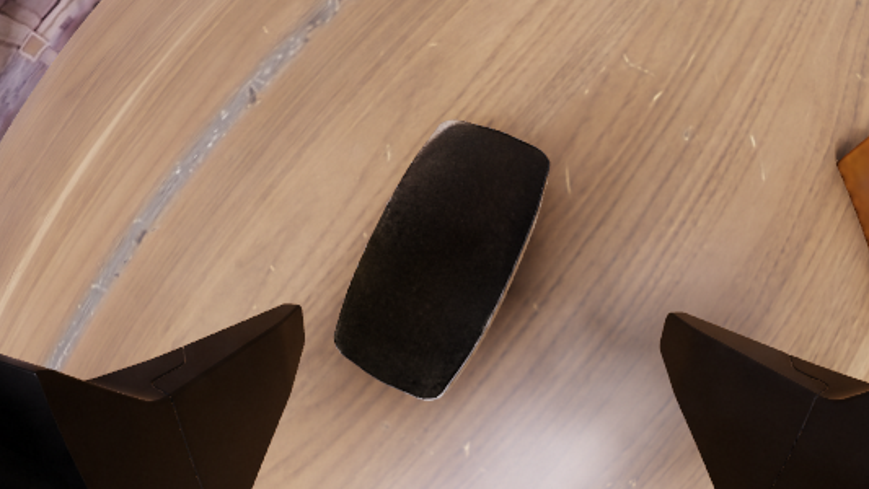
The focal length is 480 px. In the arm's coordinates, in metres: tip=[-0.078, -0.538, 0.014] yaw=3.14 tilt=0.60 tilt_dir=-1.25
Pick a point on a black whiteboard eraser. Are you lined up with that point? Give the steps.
Black whiteboard eraser: pixel (393, 308)
Where the gripper would land, going straight down: (515, 342)
Offset right in the picture: about -0.046 m
Offset up in the picture: about 0.012 m
Picture right, in the arm's axes = (cos(yaw), sin(yaw)) = (cos(3.14), sin(3.14)) = (-1.000, 0.002)
Picture up, in the arm's axes = (-sin(yaw), cos(yaw)) = (-0.002, -1.000)
Move = offset right * picture right + offset up * picture up = -0.046 * (-1.000, 0.002) + 0.012 * (-0.002, -1.000) = (0.046, -0.012) m
New position = tip + move = (-0.078, -0.538) + (0.046, -0.012) = (-0.032, -0.550) m
Length of the move = sqrt(0.046^2 + (-0.012)^2) = 0.048 m
Lined up (within 0.02 m)? 0.048 >= 0.02, so no
